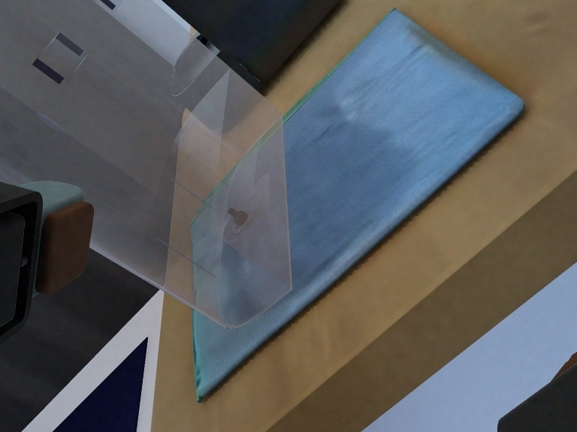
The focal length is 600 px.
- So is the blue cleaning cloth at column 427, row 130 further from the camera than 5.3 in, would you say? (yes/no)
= Yes.
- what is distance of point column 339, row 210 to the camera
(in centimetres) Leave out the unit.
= 28.4
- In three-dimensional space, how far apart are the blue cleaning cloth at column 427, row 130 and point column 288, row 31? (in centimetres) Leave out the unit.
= 25.0
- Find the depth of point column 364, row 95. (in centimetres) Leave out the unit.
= 33.8
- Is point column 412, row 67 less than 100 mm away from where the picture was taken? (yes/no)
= No.
